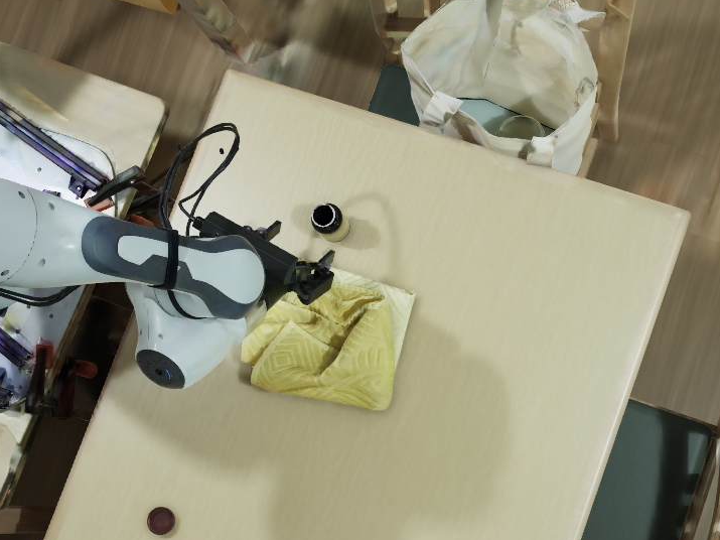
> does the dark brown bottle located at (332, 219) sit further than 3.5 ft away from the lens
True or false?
true
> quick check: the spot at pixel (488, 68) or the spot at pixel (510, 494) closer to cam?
The spot at pixel (510, 494) is closer to the camera.
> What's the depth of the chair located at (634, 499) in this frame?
6.2 ft, roughly.
